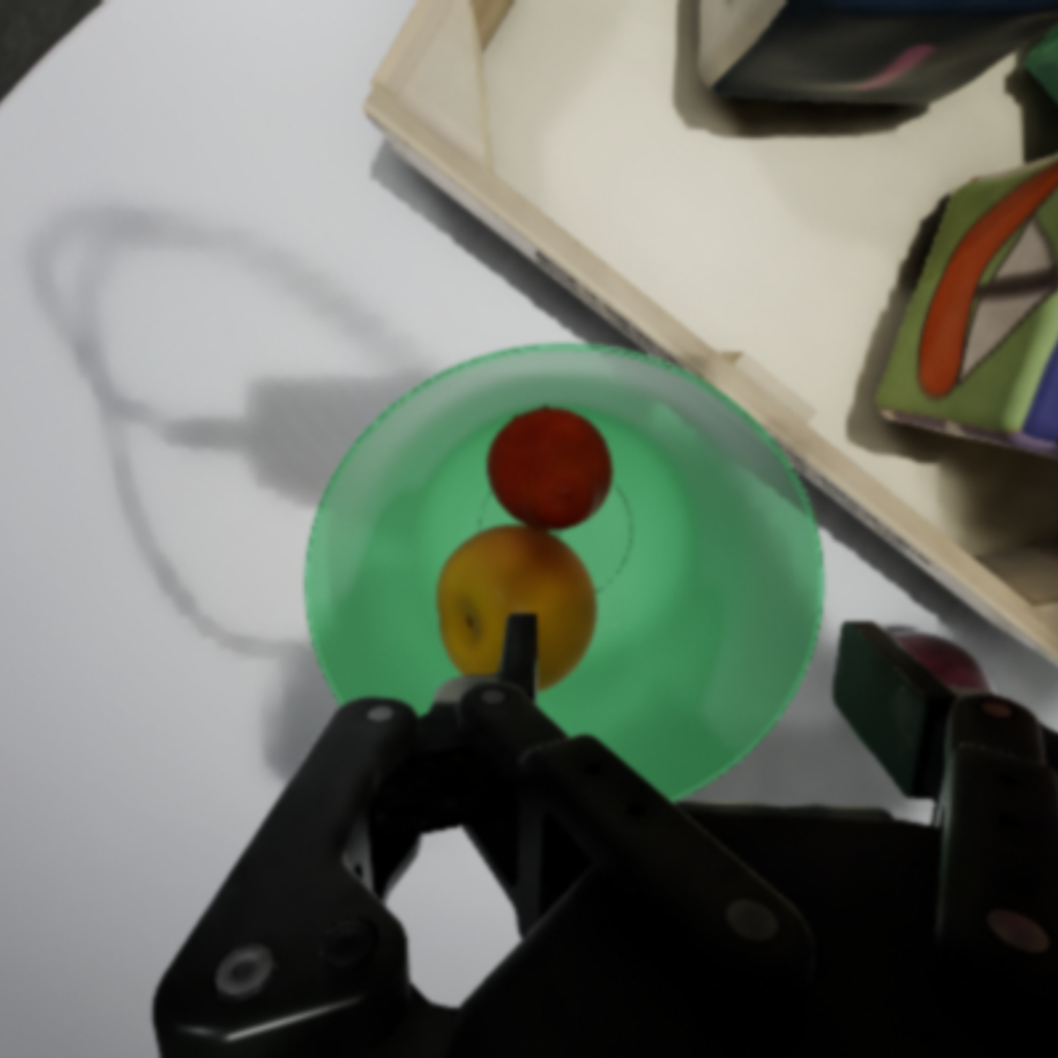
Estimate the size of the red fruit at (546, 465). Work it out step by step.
Actual size ~ 4.5 cm
Endpoints: (505, 424), (594, 514)
Size in pixels = sqrt((594 - 505)**2 + (514 - 424)**2) = 127 px
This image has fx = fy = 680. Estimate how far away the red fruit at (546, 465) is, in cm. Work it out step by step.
Distance = focal length * actual size / size in pixels = 680 * 4.5 / 127 = 24.1 cm
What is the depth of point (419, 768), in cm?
10.9
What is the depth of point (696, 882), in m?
0.072
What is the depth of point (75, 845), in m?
0.335
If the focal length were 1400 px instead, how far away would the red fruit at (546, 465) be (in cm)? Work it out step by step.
Distance = focal length * actual size / size in pixels = 1400 * 4.5 / 127 = 49.6 cm
